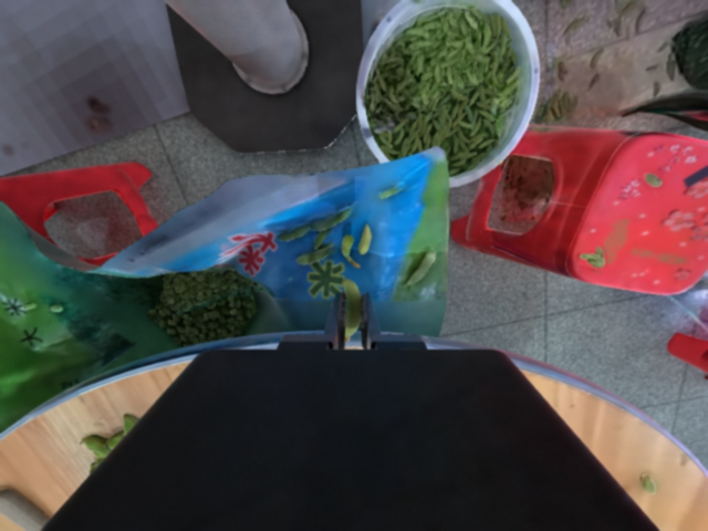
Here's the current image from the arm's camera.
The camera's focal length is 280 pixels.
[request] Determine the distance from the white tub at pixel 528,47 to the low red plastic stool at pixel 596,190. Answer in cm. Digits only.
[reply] 36.1
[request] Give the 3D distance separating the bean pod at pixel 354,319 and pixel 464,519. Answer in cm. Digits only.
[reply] 14.1
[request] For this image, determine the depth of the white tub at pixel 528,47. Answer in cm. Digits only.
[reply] 59.8
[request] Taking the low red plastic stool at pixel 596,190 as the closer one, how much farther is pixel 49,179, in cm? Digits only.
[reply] 12.7
